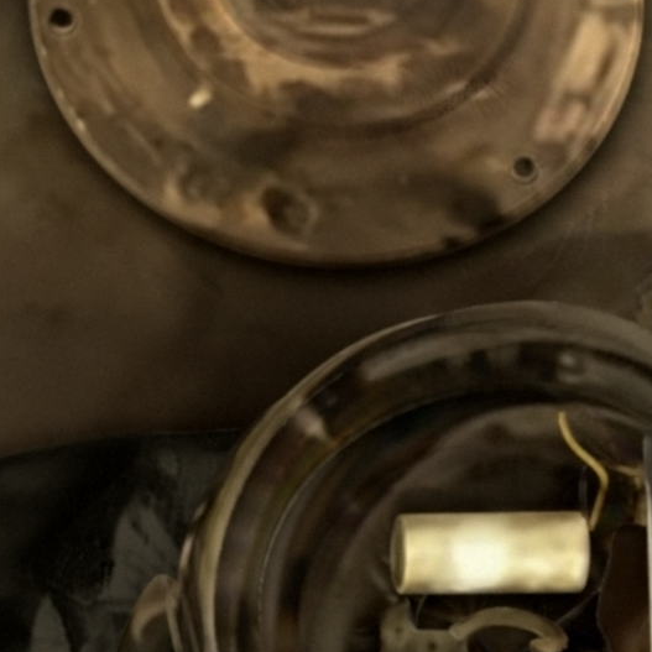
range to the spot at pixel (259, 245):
1.64 m
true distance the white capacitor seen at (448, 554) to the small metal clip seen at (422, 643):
0.03 m
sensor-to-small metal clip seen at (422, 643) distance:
1.57 m
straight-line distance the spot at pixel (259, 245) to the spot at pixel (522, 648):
0.17 m
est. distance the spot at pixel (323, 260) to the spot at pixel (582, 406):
0.11 m
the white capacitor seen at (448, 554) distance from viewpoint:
1.58 m
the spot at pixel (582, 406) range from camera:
1.60 m
